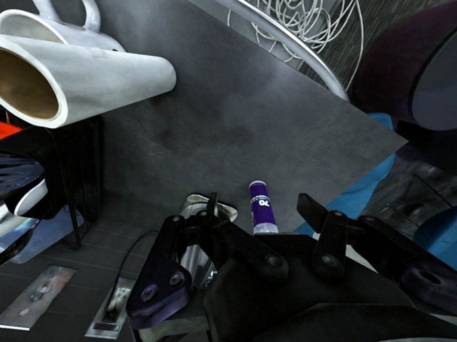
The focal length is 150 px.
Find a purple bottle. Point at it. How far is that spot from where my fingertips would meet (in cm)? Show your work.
Where the fingertips would meet: at (255, 195), depth ≈ 16.6 cm
Purple bottle: at (262, 213), depth ≈ 29.9 cm
Ahead = object depth − fingertip depth = 29.9 − 16.6 = 13.3 cm
Right of the fingertips ≈ 4.0 cm
Down from the fingertips ≈ 6.0 cm
Distance = √(ahead² + right² + down²) = √(13.3² + 4.0² + 6.0²) = 15.1 cm
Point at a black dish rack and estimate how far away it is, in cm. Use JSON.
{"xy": [71, 205], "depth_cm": 28.8}
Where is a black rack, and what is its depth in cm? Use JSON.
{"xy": [94, 156], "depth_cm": 31.1}
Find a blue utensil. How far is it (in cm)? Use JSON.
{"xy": [24, 170], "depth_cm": 16.8}
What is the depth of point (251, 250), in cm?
6.9
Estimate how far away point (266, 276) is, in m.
0.06
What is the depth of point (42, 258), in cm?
37.8
